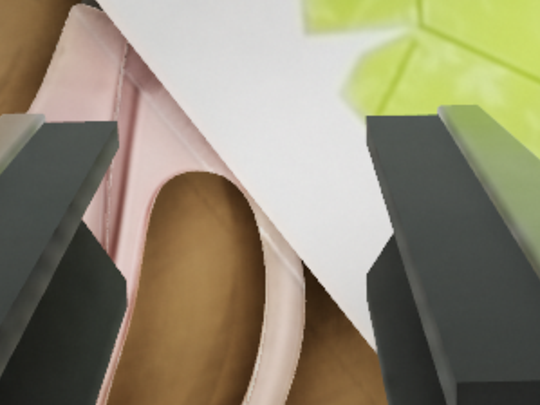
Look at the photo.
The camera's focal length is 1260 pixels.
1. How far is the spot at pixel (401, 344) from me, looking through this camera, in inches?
4.3
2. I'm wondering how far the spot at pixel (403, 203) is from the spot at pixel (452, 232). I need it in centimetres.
0.8
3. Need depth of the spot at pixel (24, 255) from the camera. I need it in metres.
0.087
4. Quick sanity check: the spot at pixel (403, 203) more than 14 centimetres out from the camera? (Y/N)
N.
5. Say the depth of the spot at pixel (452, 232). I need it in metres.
0.090
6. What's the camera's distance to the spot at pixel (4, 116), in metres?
0.129
